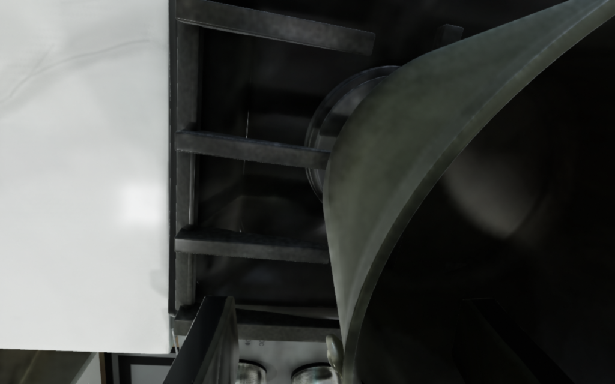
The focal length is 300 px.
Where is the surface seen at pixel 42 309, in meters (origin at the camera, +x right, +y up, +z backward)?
(-0.191, -0.085, -0.216)

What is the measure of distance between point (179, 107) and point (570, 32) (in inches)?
6.35

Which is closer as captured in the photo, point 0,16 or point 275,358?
point 0,16

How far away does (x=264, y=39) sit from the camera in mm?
189

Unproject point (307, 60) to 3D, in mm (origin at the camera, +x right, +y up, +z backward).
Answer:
(0, 86, -195)

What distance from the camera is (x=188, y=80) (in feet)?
0.504

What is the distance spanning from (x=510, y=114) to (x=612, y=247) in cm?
8.4

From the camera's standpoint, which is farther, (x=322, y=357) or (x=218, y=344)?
(x=322, y=357)

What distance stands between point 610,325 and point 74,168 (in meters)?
0.301

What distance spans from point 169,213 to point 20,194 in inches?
3.48

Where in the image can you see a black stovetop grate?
(295, 32)

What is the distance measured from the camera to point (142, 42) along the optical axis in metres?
0.165

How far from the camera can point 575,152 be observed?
16.7 cm

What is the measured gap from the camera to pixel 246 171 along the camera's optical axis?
0.715ft

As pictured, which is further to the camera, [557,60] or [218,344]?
[557,60]

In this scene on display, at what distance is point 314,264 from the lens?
0.808 feet

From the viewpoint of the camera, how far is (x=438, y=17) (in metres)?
0.194

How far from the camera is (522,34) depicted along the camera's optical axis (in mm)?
60
